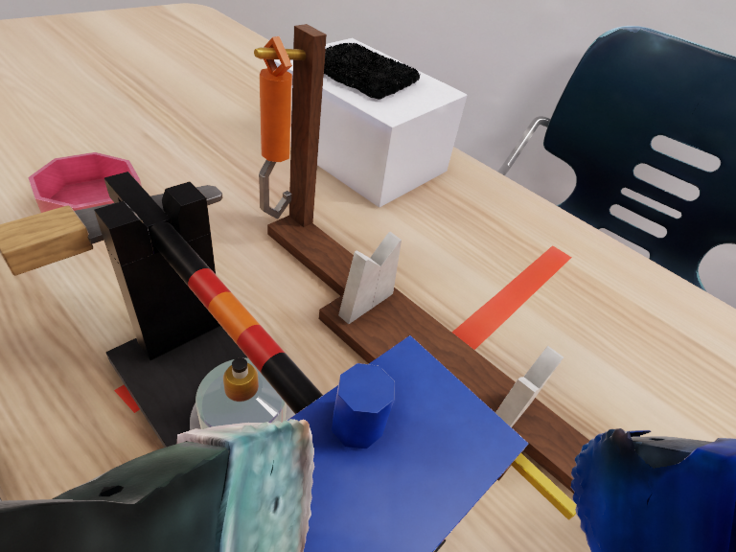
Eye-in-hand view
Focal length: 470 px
Question: How far off is the banded rod at (x=200, y=277) from whoever took this picture?
[1] 35.4 centimetres
[2] 106.4 centimetres
[3] 61.4 centimetres
[4] 20.5 centimetres
Answer: [4]

Question: I want to know how far the point at (x=610, y=143) is from the camera.
[1] 80.8 centimetres
[2] 47.5 centimetres
Answer: [1]

Question: How far does the point at (x=80, y=28) lie from the point of view of this shot?
[1] 33.8 centimetres
[2] 59.8 centimetres
Answer: [2]

Question: Please determine how far apart the banded rod at (x=200, y=277) and the point at (x=223, y=272) are.
[1] 19.6 centimetres
[2] 13.9 centimetres
Answer: [2]

Question: Could you work out the distance between the point at (x=610, y=143) and the point at (x=80, y=28)?
[1] 37.2 centimetres
[2] 178.1 centimetres
[3] 17.0 centimetres
[4] 81.4 centimetres
Answer: [4]

Question: camera to the point at (x=396, y=102) distance pls
[1] 39.6 centimetres
[2] 21.1 centimetres
[3] 11.2 centimetres
Answer: [1]

Question: How far is the point at (x=448, y=237) from where the picture was taken?
[1] 176.4 centimetres
[2] 84.5 centimetres
[3] 40.5 centimetres
[4] 19.4 centimetres
Answer: [3]

Question: Camera distance of the point at (x=223, y=272)?
[1] 113.0 centimetres
[2] 18.6 centimetres
[3] 34.0 centimetres
[4] 62.0 centimetres
Answer: [3]

